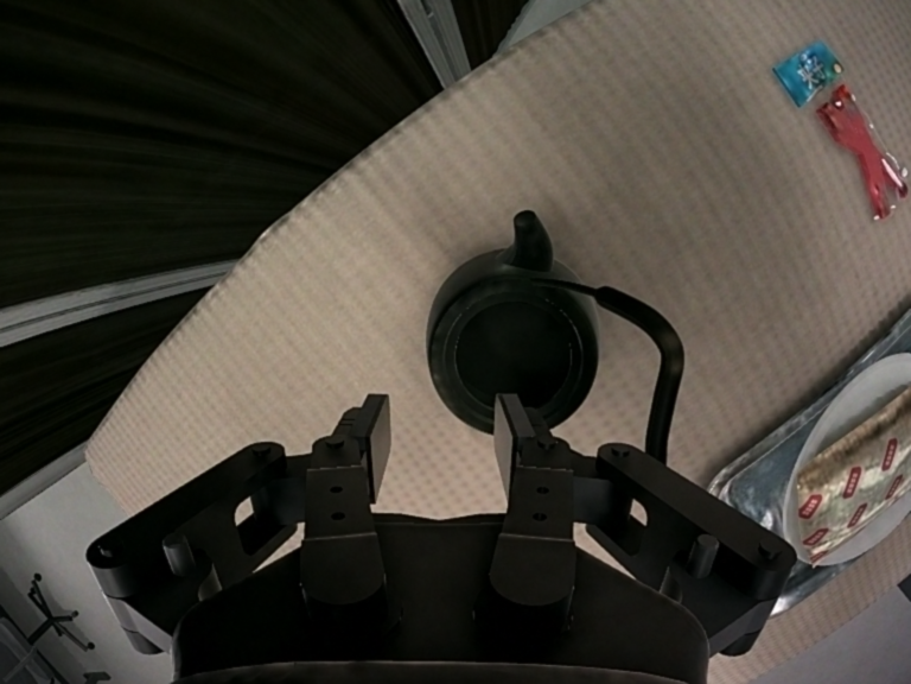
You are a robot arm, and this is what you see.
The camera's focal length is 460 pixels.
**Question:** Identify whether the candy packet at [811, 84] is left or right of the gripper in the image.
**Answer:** right

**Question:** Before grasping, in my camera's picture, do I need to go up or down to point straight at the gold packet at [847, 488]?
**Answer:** down

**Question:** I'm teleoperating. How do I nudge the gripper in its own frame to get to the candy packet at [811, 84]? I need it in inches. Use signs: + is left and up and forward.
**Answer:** [-9.2, +7.0, +3.2]

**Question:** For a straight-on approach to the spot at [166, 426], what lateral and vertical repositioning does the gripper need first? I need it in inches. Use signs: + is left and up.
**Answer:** [+9.1, -3.2]

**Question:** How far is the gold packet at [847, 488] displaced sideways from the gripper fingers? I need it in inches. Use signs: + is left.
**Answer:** -11.0

